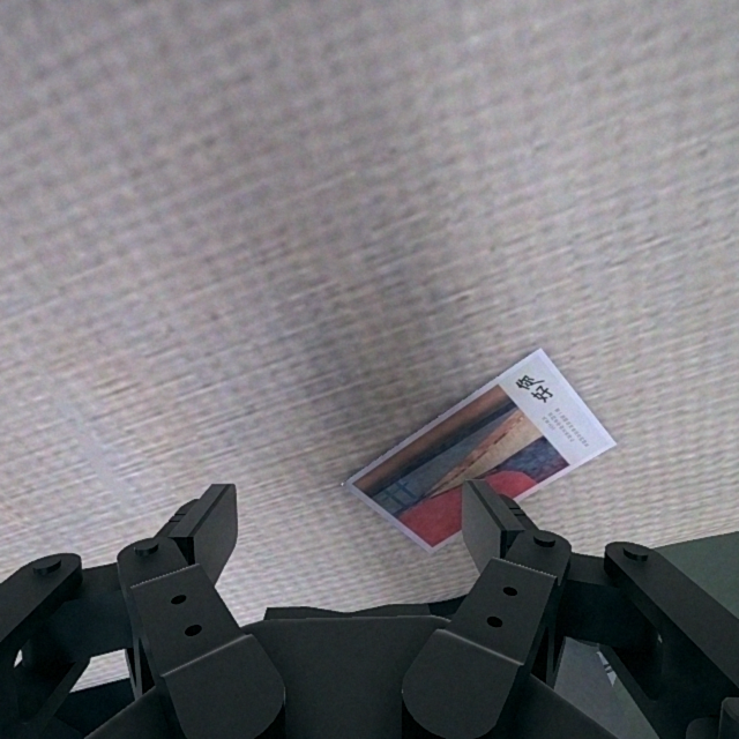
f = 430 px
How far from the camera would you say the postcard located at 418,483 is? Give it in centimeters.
The depth is 26.2 centimeters.

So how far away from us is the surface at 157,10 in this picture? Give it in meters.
Around 0.147 meters.

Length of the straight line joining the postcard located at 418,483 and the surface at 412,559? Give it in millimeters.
My estimate is 78 millimeters.

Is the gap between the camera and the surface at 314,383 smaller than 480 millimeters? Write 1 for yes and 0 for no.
1

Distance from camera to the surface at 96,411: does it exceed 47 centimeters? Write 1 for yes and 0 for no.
0

